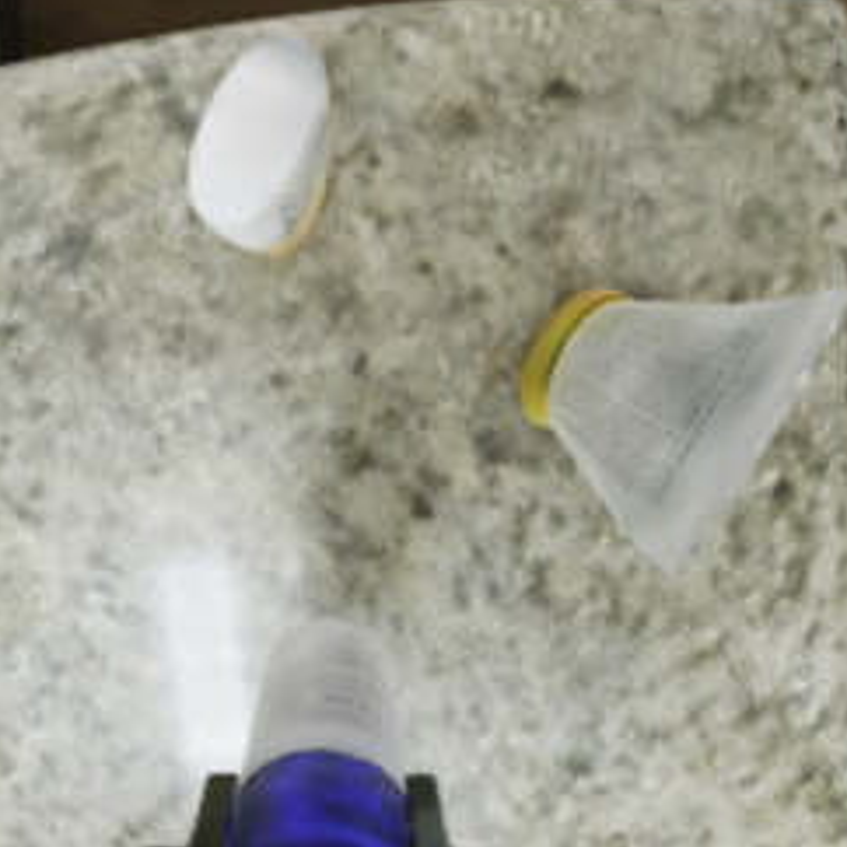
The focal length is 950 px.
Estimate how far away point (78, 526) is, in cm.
30.9
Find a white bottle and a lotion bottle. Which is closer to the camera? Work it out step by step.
White bottle: pixel (274, 187), depth ≈ 18.0 cm
Lotion bottle: pixel (341, 705), depth ≈ 20.4 cm
Compare the depths: 18.0 < 20.4
Closer to the camera: white bottle
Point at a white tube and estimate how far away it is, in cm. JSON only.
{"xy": [684, 425], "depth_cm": 17.2}
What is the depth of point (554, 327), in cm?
28.4
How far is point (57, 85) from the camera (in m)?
0.293
